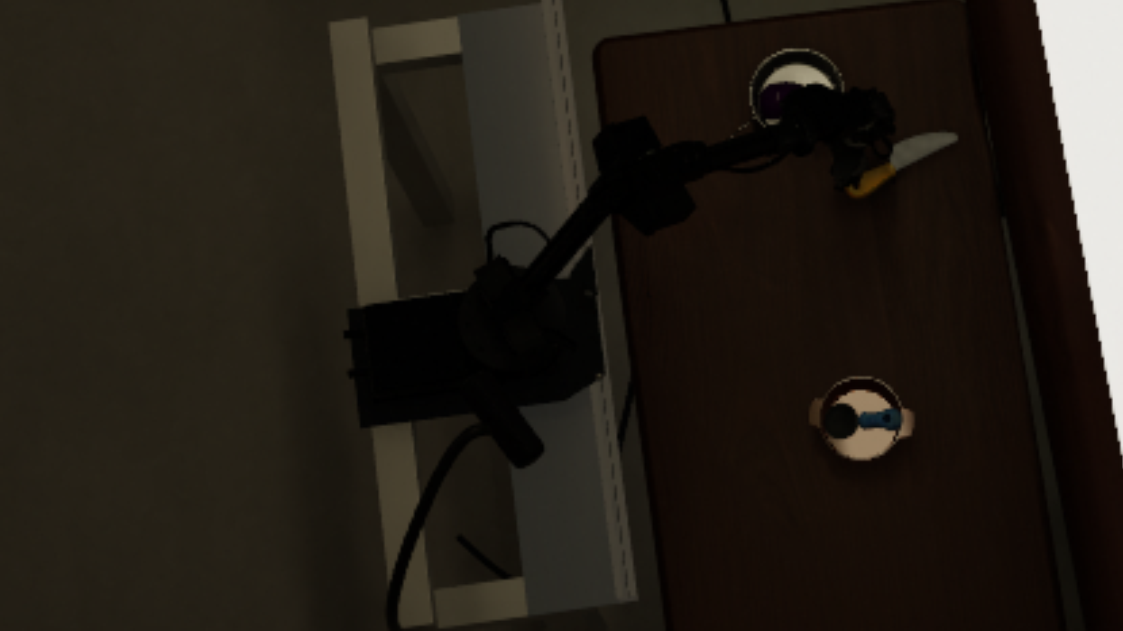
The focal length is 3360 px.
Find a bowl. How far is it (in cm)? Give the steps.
Position in the image: (880, 394)
Endpoints: (835, 384), (888, 452)
Apparent span = √((888 - 835)² + (452 - 384)²) = 86 px
Actual span ≈ 8.8 cm
Depth = focal length × actual span / apparent span = 3360 × 8.8 / 86 = 343.8 cm
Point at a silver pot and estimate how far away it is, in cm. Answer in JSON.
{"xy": [775, 66], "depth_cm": 347.6}
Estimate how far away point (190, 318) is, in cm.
413.7
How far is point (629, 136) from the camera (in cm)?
308.0
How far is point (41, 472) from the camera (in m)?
4.091
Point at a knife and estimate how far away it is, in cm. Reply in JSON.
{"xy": [905, 155], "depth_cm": 344.4}
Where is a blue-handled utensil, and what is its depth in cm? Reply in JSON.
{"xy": [845, 418], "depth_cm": 337.6}
